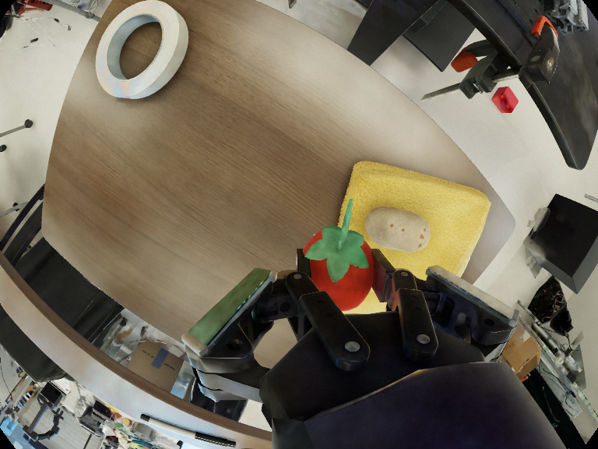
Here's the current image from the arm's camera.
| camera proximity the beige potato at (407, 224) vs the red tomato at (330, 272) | red tomato |
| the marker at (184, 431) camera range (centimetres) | 21.9 |
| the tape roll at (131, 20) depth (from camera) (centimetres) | 15.9 |
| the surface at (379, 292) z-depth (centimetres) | 14.2 |
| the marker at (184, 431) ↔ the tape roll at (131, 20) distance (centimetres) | 49.1 |
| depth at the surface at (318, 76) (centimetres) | 21.0 |
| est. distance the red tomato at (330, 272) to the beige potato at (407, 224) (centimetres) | 10.2 |
